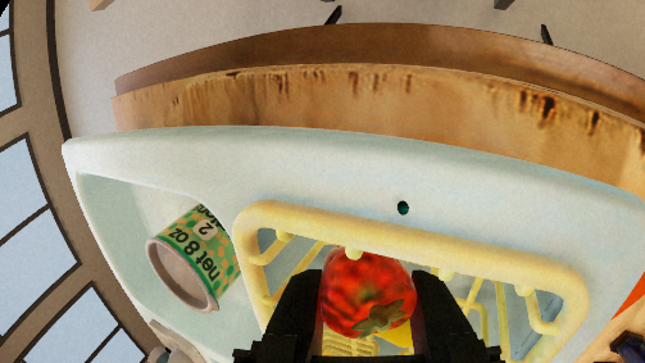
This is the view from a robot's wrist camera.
> Is 0.5m more than the distance from the fingertips to the faucet at [171, 336]? Yes or no?
Yes
